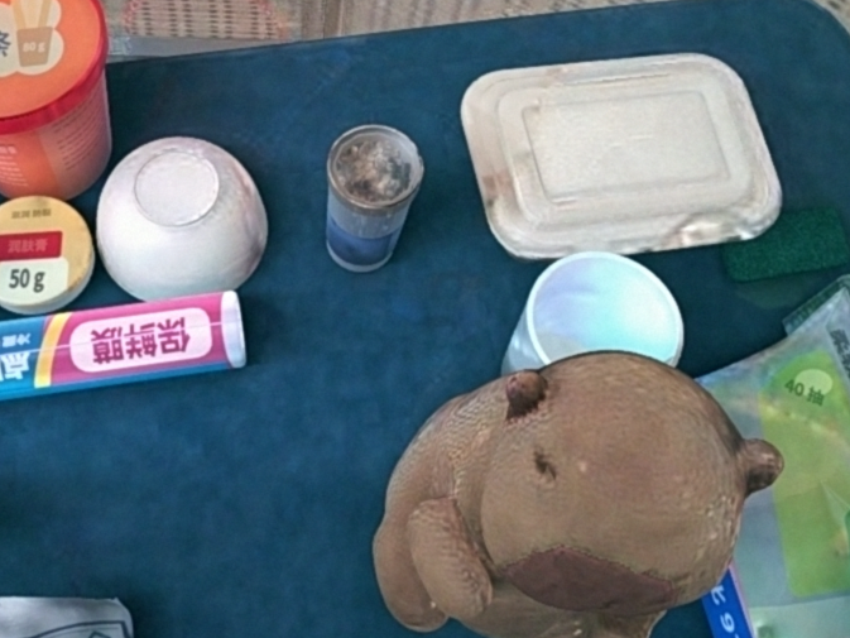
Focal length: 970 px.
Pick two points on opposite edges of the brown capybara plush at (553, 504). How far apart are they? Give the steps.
Actual span ≈ 15.3 cm
Endpoints: (419, 430), (710, 591)
Span in pixels = √((710 - 419)² + (591 - 430)²) = 333 px
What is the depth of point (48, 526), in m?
0.54
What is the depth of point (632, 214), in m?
0.56
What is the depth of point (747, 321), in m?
0.61
